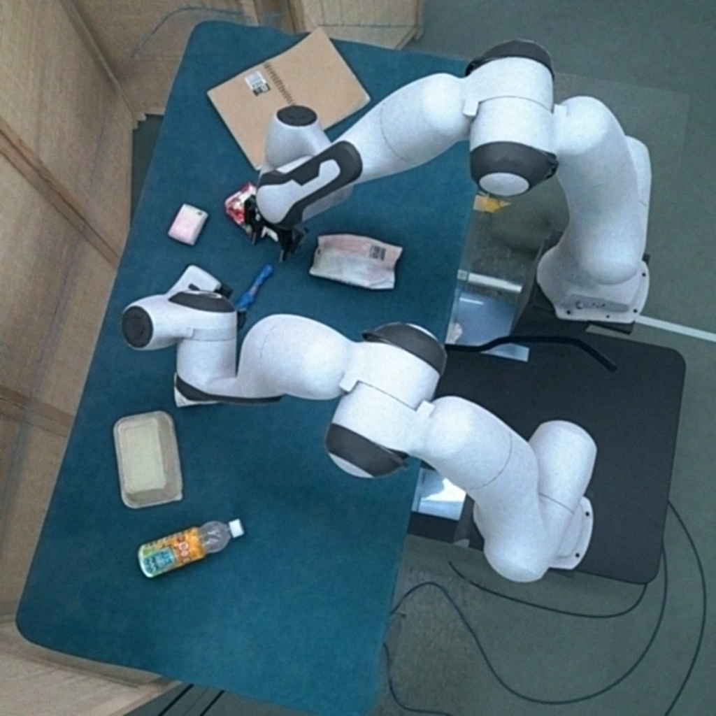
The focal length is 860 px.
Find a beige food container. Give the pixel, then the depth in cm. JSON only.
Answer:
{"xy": [153, 473], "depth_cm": 164.8}

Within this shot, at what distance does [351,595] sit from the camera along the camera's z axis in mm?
1632

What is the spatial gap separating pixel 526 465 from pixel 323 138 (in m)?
0.65

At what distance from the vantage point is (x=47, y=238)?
2033 mm

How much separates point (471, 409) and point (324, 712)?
2.545 ft

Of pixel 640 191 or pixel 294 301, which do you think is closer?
pixel 640 191

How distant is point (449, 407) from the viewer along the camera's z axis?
112.2cm

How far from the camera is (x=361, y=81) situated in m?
1.89

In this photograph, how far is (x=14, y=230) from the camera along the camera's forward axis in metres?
1.88

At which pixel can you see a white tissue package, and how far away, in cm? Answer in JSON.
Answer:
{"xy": [367, 254], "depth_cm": 176.8}

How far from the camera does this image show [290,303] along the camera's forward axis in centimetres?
177.5

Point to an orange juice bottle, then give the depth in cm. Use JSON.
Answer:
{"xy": [201, 544], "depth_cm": 161.1}

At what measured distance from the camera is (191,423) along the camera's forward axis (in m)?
1.72

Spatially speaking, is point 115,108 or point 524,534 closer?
point 524,534

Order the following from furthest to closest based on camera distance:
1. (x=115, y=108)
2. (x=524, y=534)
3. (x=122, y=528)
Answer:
1. (x=115, y=108)
2. (x=122, y=528)
3. (x=524, y=534)

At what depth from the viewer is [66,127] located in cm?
211.1

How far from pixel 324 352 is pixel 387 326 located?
101 millimetres

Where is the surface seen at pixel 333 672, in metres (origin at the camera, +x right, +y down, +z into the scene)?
(-0.046, 0.587, 1.600)

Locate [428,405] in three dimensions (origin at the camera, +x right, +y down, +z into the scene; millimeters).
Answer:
(93, 62, 1135)

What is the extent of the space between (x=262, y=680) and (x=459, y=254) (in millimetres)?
926
